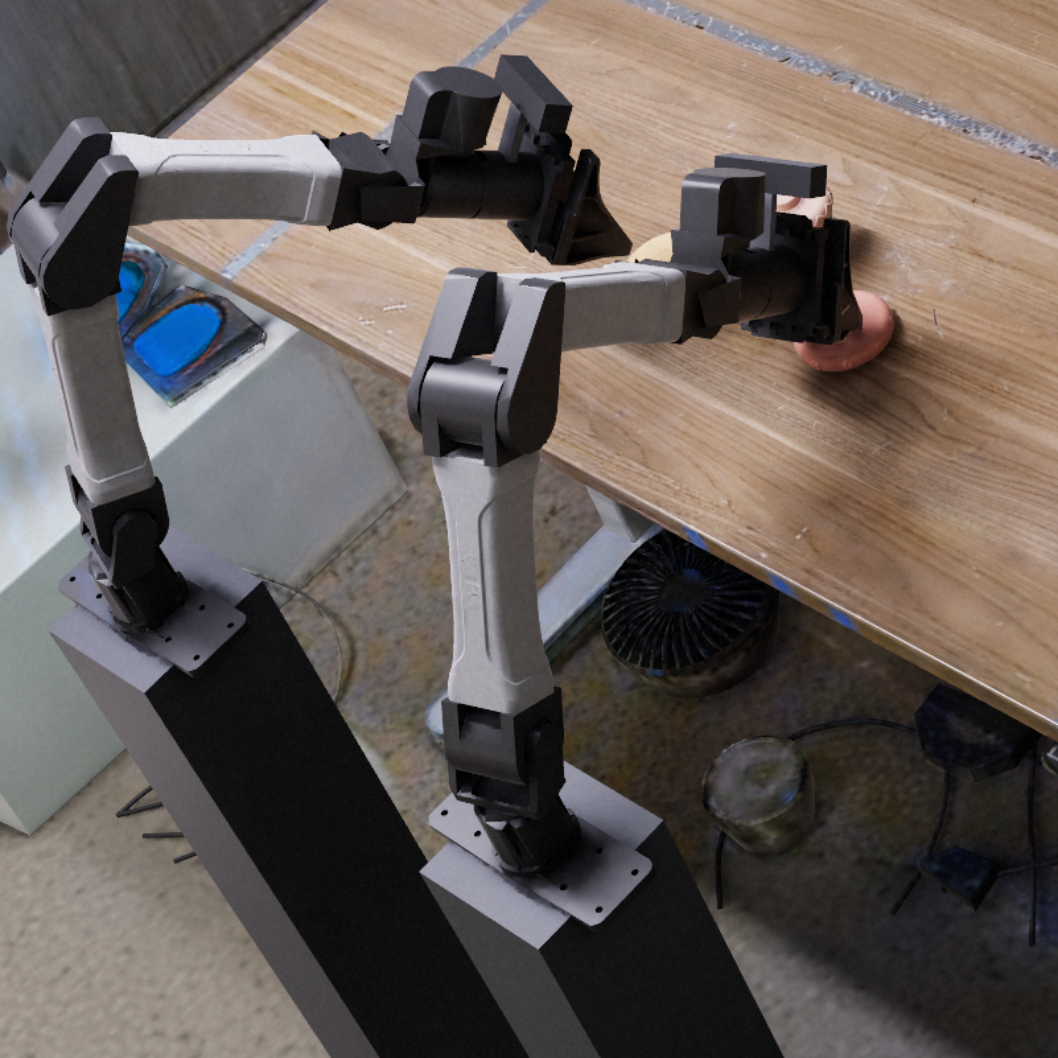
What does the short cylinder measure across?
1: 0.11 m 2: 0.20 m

1

